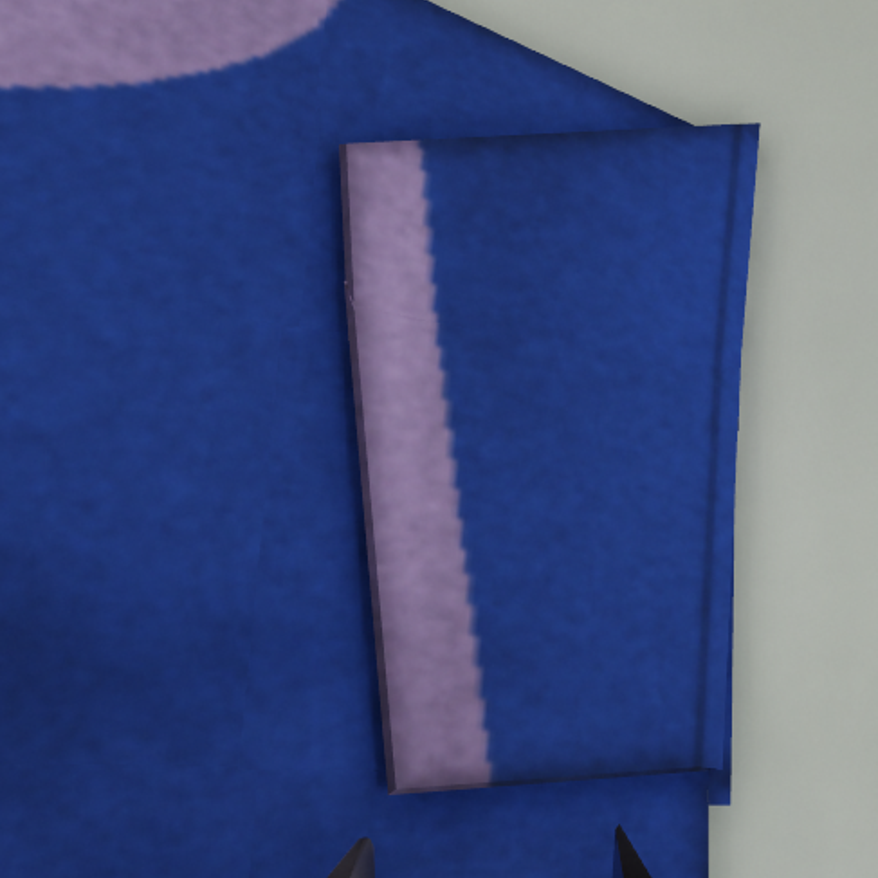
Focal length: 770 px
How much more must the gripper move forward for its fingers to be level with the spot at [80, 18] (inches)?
3.2
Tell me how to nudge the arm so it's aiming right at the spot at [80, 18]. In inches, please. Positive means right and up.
(-2.8, 4.0)
